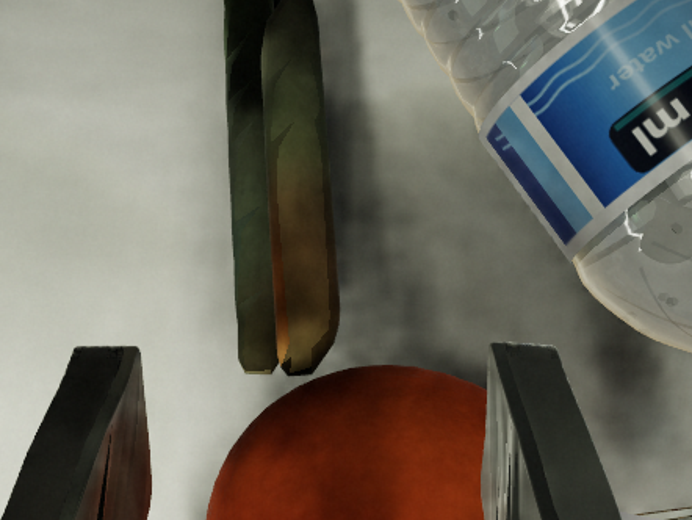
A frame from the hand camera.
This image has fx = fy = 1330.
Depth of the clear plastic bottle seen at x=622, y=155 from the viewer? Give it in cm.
25.5cm
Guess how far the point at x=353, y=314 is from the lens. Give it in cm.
30.4cm
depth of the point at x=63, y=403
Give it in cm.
12.7cm
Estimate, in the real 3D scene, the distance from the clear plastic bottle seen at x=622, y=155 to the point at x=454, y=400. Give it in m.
0.057m
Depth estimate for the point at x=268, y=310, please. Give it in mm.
258mm
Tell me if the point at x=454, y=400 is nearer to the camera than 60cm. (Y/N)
Y
